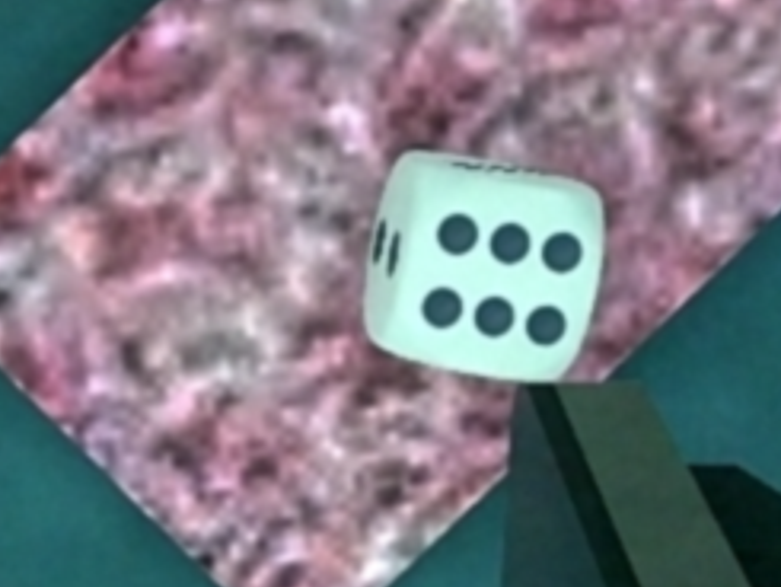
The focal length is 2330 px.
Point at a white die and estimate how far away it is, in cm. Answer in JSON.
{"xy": [457, 228], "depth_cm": 20.1}
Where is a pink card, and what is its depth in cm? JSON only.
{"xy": [173, 205], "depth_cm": 21.6}
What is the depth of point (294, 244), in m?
0.22
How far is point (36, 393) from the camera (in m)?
0.22
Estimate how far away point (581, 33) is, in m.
0.22
